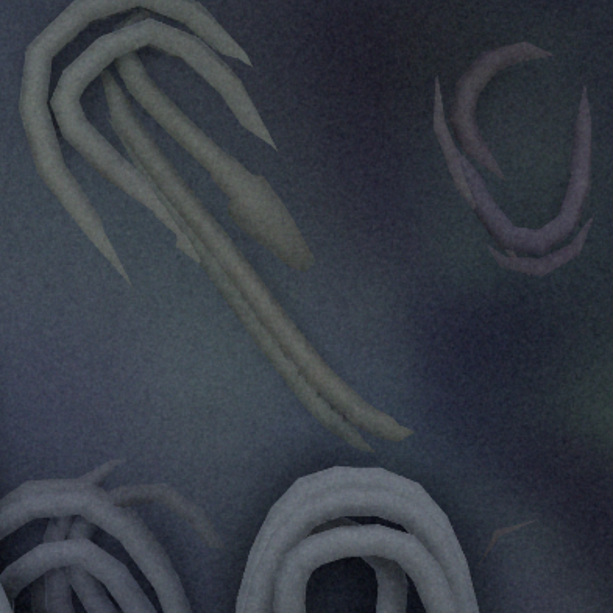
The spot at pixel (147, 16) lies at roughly 14.9 cm from the camera.
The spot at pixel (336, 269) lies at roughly 15.1 cm from the camera.
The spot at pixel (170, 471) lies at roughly 14.9 cm from the camera.
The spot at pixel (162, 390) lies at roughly 14.8 cm from the camera.
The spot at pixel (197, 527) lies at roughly 14.9 cm from the camera.
